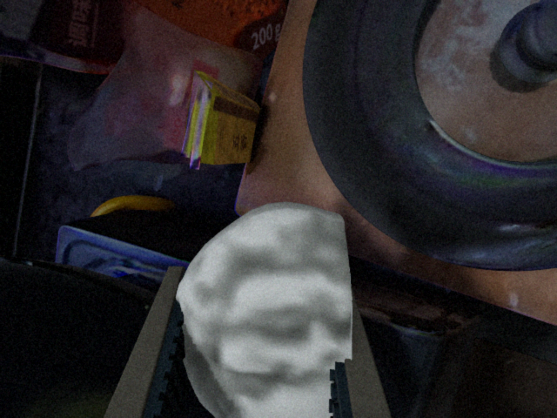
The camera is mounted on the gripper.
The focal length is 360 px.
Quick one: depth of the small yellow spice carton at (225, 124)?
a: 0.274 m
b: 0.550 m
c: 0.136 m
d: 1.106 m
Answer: a
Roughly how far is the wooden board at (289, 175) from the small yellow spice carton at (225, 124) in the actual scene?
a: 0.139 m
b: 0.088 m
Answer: b
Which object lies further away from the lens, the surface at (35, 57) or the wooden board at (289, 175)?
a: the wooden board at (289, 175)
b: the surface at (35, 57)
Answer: a
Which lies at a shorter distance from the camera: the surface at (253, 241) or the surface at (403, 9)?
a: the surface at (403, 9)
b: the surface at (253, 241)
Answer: b
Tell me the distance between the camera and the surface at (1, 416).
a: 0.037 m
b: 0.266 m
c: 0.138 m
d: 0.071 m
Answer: b
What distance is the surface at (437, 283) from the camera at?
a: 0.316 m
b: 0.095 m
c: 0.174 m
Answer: a
